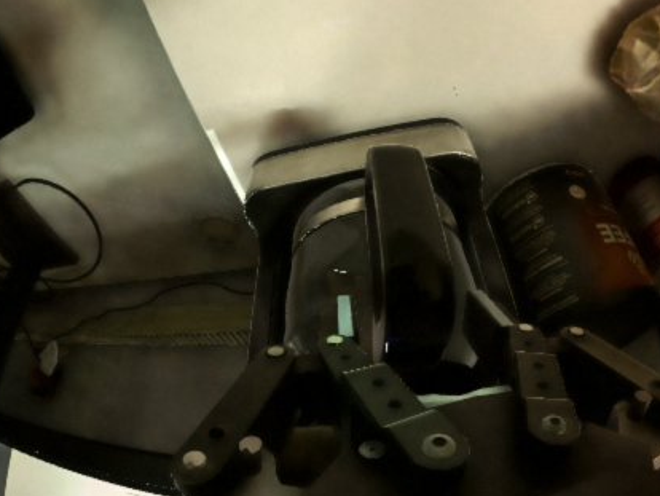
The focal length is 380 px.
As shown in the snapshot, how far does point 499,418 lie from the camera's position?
0.079 meters

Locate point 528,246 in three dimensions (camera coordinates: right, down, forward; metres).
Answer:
(0.178, 0.000, 0.307)

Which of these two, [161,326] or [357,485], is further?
[161,326]

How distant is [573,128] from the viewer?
0.954 ft

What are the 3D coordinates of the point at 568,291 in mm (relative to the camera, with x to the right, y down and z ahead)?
(190, 37, 260)

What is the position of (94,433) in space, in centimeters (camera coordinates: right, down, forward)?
(-44.3, 35.6, 56.0)

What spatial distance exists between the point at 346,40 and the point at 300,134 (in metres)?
0.093

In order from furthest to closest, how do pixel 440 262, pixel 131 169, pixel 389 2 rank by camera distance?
pixel 131 169 → pixel 389 2 → pixel 440 262

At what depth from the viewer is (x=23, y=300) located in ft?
1.262

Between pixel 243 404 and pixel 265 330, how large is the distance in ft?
0.645

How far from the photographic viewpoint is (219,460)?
0.227 feet

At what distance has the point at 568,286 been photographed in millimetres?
261

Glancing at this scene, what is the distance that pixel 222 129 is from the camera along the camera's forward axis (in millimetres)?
301

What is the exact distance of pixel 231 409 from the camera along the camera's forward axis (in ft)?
0.284

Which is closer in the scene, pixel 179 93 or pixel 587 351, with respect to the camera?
pixel 587 351

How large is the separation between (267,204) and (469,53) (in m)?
0.202

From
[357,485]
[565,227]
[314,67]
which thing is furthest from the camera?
[565,227]

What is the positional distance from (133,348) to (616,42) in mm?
855

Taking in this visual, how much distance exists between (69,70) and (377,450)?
51.9 centimetres

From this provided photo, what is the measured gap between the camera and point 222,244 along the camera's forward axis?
0.635m

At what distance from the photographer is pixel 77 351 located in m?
0.683

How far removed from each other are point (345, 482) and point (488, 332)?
8.6 centimetres

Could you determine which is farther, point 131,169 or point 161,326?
point 161,326
